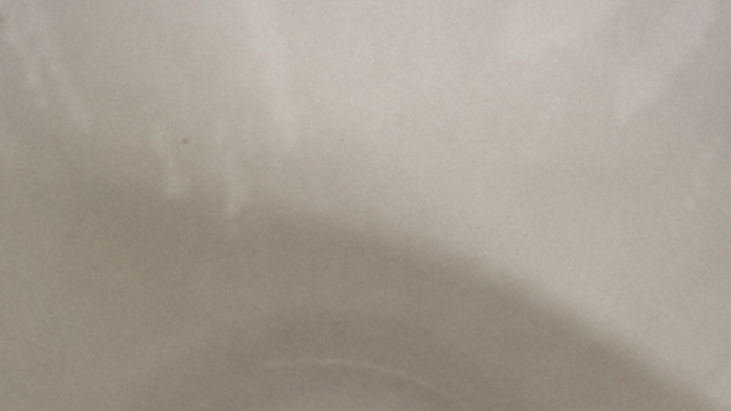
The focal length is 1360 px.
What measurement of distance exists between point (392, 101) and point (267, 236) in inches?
0.99

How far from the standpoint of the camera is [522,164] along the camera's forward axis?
13.1 cm

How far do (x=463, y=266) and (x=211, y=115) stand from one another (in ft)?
0.115

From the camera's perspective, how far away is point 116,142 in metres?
0.125

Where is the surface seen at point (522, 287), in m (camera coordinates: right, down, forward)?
(0.017, 0.009, 0.145)

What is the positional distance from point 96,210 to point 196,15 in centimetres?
2.4

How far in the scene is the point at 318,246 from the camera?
14.9 cm

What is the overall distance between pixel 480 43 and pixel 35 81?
0.039 m

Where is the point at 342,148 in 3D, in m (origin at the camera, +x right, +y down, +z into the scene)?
(-0.002, -0.006, 0.136)

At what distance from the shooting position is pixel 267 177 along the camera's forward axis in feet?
0.454

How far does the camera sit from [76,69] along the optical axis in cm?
11.4

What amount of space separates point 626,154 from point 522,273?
2.6 centimetres

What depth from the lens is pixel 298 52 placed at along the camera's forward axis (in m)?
0.124

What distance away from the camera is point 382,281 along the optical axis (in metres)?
0.153

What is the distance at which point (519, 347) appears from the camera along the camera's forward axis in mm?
151

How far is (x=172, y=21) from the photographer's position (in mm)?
116

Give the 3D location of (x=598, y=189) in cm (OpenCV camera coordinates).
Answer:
(2.2, -0.1, 12.7)
